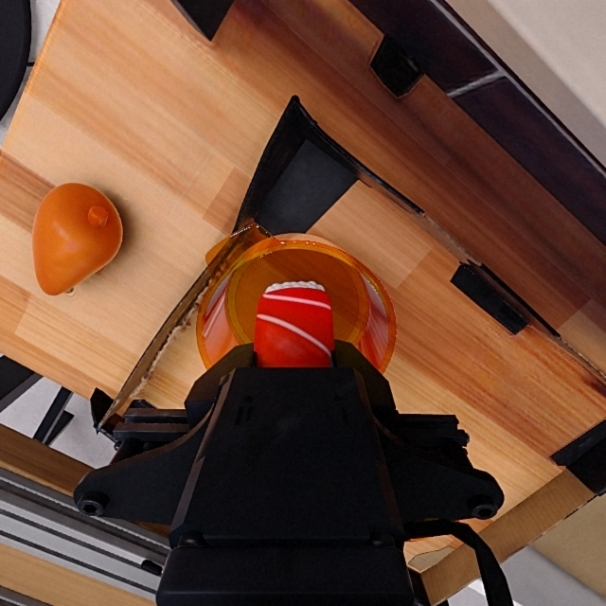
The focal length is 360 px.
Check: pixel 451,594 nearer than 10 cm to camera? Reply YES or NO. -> NO
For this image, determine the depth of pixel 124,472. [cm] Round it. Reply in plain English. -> Its depth is about 8 cm.
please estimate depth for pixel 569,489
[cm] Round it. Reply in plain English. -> About 23 cm.
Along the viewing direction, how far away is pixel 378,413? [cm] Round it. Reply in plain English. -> 10 cm.
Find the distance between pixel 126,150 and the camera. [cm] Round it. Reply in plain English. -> 17 cm or so.
